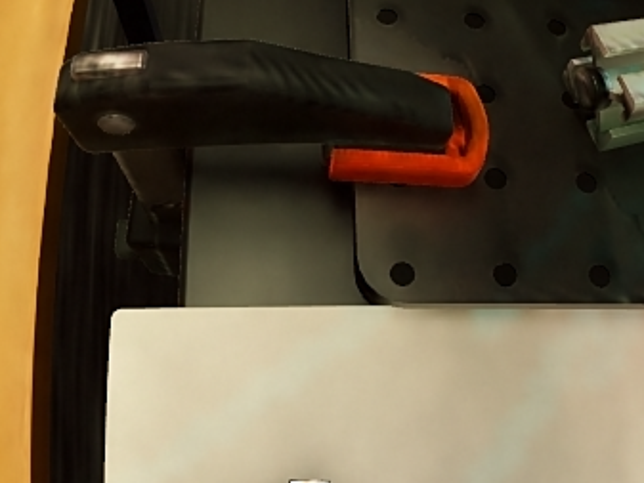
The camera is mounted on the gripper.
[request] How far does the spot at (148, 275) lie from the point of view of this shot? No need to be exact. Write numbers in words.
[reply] one hundred one centimetres
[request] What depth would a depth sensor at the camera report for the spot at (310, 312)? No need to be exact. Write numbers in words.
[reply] sixteen centimetres
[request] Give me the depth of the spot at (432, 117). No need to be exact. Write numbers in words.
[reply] sixteen centimetres
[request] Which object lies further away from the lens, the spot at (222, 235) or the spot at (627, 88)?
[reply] the spot at (222, 235)
